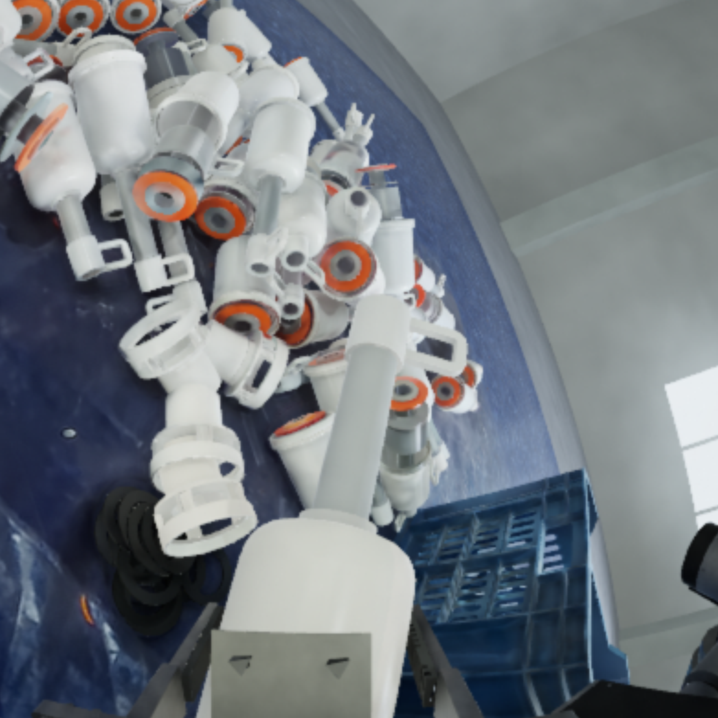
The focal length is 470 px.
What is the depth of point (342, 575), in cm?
14.8
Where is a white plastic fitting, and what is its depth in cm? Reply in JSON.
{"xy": [206, 425], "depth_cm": 38.1}
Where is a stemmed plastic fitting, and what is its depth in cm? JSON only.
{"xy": [127, 125], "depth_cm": 35.8}
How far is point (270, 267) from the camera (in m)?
0.442
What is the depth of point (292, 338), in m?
0.590
